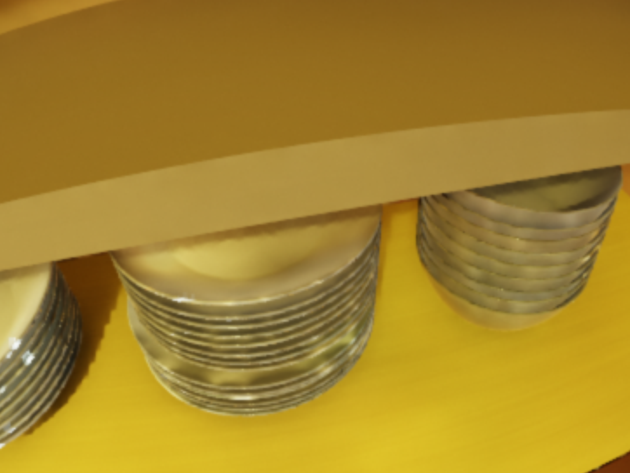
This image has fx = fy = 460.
Which object has the greater depth, pixel (361, 200) or pixel (575, 418)? My answer is pixel (575, 418).
how far away is the soup bowl at pixel (493, 317) from the camera in this shot Somewhere near 32.7 cm.
Can you tell how far pixel (288, 299) is from the camera? Depth: 26.1 cm.
Tell me the distance between the camera and pixel (124, 270). Roughly 25.5 cm from the viewpoint.
Is pixel (40, 93) or pixel (382, 133) the nearer one? Pixel (382, 133) is nearer.
